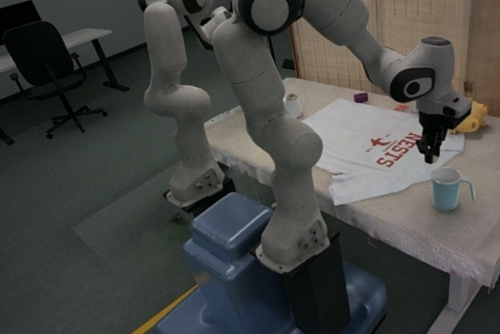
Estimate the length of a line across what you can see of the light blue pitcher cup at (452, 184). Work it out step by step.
Actual size ≈ 11.3 cm
Opposite edges: (451, 167), (454, 207)
Size in the image = √((454 - 451)² + (207 - 167)²) = 40 px
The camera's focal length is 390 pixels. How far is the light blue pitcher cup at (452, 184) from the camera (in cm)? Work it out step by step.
Distance = focal length × actual size / size in the image = 390 × 11.3 / 40 = 110.2 cm
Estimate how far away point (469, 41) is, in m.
1.432
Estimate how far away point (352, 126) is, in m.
1.618
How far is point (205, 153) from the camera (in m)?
1.352
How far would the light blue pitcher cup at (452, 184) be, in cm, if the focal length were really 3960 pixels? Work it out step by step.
Distance = focal length × actual size / size in the image = 3960 × 11.3 / 40 = 1118.7 cm
